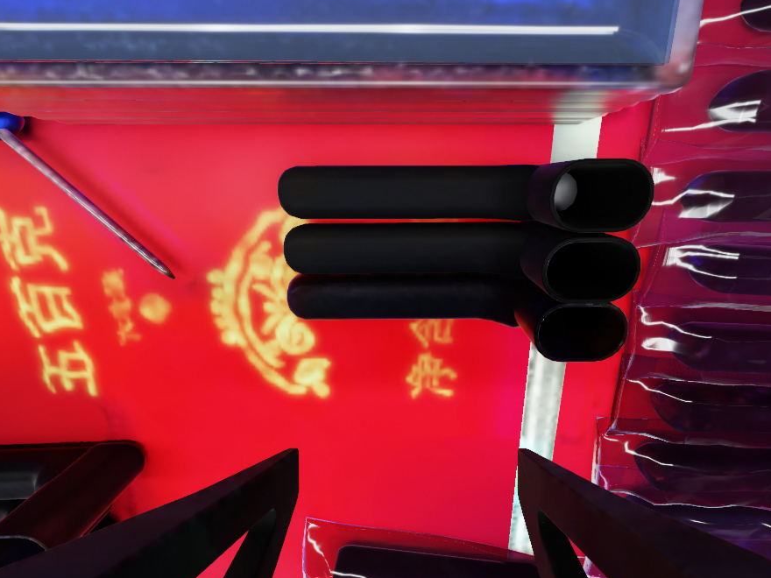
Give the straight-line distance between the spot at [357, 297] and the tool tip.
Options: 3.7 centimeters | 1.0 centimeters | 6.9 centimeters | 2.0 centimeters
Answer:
6.9 centimeters
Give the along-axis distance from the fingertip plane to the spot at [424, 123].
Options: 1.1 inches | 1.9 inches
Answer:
1.9 inches
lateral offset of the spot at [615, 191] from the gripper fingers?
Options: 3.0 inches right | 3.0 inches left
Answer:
3.0 inches right
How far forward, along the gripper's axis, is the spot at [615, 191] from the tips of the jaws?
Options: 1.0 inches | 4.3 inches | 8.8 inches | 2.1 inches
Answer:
1.0 inches
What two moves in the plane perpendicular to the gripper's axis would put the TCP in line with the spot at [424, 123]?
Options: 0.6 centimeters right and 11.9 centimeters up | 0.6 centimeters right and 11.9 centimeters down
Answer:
0.6 centimeters right and 11.9 centimeters up
